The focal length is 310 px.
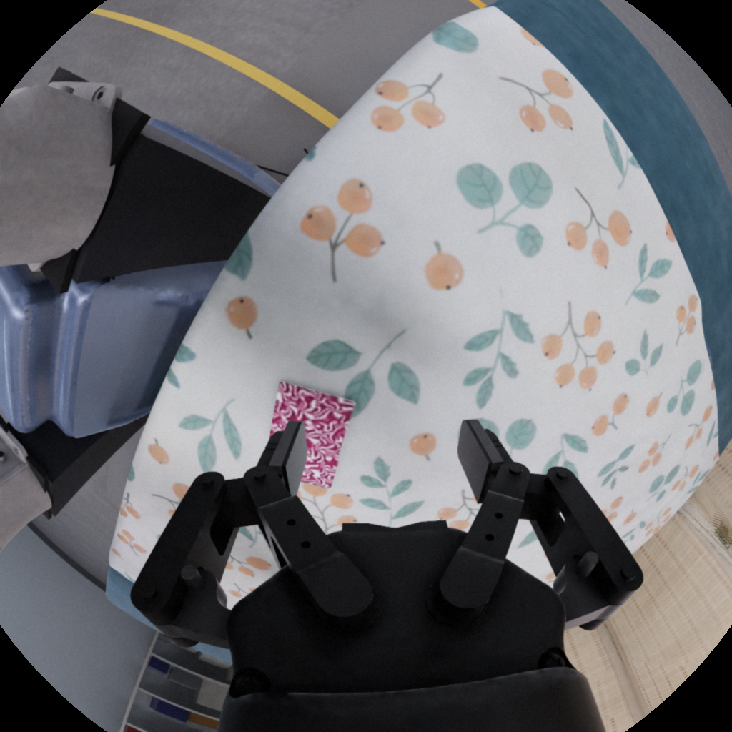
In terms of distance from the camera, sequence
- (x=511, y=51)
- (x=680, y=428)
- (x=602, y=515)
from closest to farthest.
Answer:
(x=602, y=515)
(x=511, y=51)
(x=680, y=428)

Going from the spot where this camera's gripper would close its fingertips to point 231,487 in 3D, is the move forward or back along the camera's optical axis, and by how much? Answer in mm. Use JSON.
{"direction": "back", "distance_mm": 49}

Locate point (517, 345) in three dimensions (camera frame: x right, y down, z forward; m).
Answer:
(0.108, -0.015, 0.202)

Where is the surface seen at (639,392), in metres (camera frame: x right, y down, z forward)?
(0.266, 0.025, 0.217)

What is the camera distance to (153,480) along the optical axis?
0.252 meters

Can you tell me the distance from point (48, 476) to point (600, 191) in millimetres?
752

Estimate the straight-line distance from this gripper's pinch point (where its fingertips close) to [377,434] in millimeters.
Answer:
81

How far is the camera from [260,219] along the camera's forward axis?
0.173 meters

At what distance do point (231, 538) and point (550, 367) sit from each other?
0.757ft

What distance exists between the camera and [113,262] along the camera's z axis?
218 millimetres

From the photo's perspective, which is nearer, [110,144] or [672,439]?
[110,144]

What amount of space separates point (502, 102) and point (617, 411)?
279 mm

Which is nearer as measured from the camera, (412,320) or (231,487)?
(231,487)

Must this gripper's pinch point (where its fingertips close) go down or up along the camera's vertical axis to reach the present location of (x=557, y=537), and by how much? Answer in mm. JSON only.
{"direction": "down", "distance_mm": 30}

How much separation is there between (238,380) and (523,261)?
21.7cm

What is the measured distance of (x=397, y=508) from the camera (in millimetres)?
255

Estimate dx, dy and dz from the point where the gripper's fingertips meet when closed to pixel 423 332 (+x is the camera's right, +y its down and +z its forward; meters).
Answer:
(0.029, -0.055, 0.052)

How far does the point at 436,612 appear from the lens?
0.172 feet

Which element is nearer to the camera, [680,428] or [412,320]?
[412,320]

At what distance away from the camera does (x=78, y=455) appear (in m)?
0.352

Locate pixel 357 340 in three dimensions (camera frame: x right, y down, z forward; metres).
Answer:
(-0.006, -0.017, 0.201)

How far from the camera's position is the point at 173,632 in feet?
0.157

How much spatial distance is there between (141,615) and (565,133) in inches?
43.21

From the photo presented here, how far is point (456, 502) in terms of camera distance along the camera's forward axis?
254mm

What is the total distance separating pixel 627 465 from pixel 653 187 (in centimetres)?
28.9

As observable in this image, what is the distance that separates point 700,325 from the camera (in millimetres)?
191

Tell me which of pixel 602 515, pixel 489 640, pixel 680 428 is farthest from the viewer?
pixel 680 428
